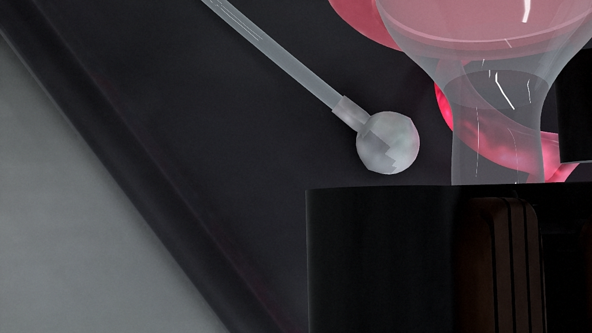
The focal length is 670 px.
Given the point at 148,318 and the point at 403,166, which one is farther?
the point at 403,166

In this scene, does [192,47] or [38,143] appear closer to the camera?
[38,143]

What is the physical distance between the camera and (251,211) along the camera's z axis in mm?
178

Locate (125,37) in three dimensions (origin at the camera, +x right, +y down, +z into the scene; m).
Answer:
(-0.046, -0.034, 0.180)

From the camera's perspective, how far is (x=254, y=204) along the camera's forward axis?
179mm

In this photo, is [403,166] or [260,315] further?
[403,166]

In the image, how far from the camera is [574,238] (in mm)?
76

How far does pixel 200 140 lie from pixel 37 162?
4.1 cm

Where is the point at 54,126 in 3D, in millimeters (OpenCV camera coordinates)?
(-60, -10, 168)

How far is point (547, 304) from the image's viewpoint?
6.8 centimetres

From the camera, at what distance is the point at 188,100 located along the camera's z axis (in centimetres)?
18.1

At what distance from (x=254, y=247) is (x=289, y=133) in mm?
35

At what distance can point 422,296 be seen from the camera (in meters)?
0.05

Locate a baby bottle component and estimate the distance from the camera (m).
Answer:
[390,140], 0.181 m

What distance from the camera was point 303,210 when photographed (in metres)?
0.18

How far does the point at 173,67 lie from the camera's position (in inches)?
7.18

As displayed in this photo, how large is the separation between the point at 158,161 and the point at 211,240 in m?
0.02

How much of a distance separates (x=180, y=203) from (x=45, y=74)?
42 millimetres
